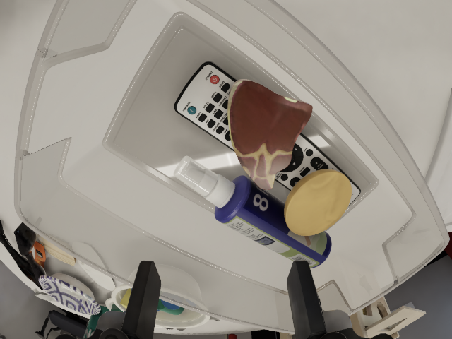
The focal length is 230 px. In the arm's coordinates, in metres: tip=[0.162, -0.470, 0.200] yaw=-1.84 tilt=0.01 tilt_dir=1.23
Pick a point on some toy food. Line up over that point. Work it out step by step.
Toy food: at (323, 200)
Where the gripper would land: (226, 148)
Gap right in the image: about 0.089 m
Gap up in the image: about -0.032 m
Image right, in the arm's axes = (cos(yaw), sin(yaw)) = (cos(-1.84), sin(-1.84)) = (-0.266, -0.964)
Image up, in the arm's axes = (-sin(yaw), cos(yaw)) = (0.964, -0.266)
Move = gap right * image right + gap up * image up = 0.089 * (-0.266, -0.964) + (-0.032) * (0.964, -0.266) = (-0.055, -0.077) m
New position = tip + move = (0.162, -0.470) + (-0.055, -0.077) = (0.107, -0.547) m
Distance to move = sqrt((-0.055)^2 + (-0.077)^2) = 0.095 m
Lined up before moving (within 0.02 m)? 0.095 >= 0.02, so no
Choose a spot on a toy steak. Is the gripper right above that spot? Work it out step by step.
Toy steak: at (266, 119)
Where the gripper would land: (226, 148)
Gap right in the image: about 0.030 m
Gap up in the image: about 0.041 m
Image right, in the arm's axes = (cos(yaw), sin(yaw)) = (cos(-1.84), sin(-1.84)) = (-0.266, -0.964)
Image up, in the arm's axes = (-sin(yaw), cos(yaw)) = (0.964, -0.266)
Move = gap right * image right + gap up * image up = 0.030 * (-0.266, -0.964) + 0.041 * (0.964, -0.266) = (0.032, -0.040) m
New position = tip + move = (0.162, -0.470) + (0.032, -0.040) = (0.194, -0.510) m
Distance to move = sqrt(0.032^2 + (-0.040)^2) = 0.051 m
Lined up (within 0.02 m)? 0.051 >= 0.02, so no
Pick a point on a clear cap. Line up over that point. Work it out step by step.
Clear cap: at (186, 171)
Where the gripper would land: (226, 148)
Gap right in the image: about -0.034 m
Gap up in the image: about -0.007 m
Image right, in the arm's axes = (cos(yaw), sin(yaw)) = (cos(-1.84), sin(-1.84)) = (-0.266, -0.964)
Image up, in the arm's axes = (-sin(yaw), cos(yaw)) = (0.964, -0.266)
Move = gap right * image right + gap up * image up = -0.034 * (-0.266, -0.964) + (-0.007) * (0.964, -0.266) = (0.002, 0.035) m
New position = tip + move = (0.162, -0.470) + (0.002, 0.035) = (0.164, -0.435) m
Distance to move = sqrt(0.002^2 + 0.035^2) = 0.035 m
Lined up before moving (within 0.02 m)? 0.035 >= 0.02, so no
